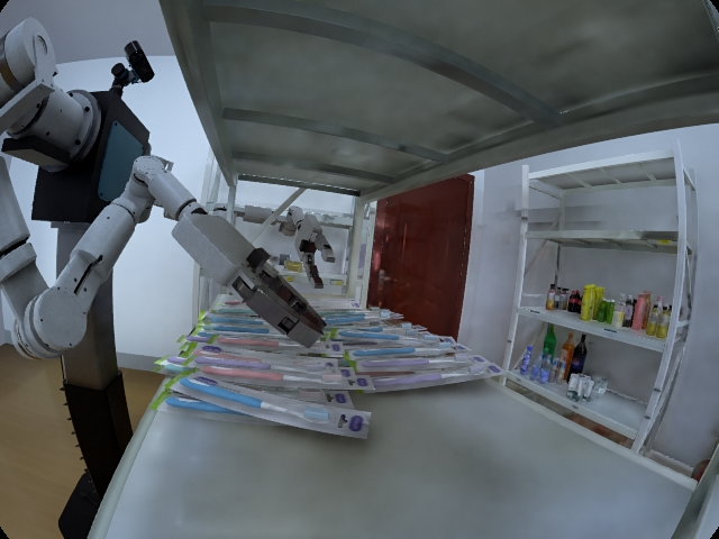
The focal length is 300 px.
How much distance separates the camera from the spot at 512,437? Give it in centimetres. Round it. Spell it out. twenty-eight centimetres
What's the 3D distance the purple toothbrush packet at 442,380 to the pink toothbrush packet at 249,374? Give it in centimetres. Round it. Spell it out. twenty-six centimetres
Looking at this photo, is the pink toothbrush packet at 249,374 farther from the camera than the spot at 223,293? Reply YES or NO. NO
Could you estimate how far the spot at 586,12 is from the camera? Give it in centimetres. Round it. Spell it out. fourteen centimetres
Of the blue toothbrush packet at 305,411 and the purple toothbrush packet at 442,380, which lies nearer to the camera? the blue toothbrush packet
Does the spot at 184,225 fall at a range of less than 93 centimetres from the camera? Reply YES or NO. YES
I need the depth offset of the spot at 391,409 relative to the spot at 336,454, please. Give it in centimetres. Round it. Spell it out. ten centimetres
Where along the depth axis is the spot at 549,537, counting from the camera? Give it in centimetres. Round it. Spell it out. thirteen centimetres
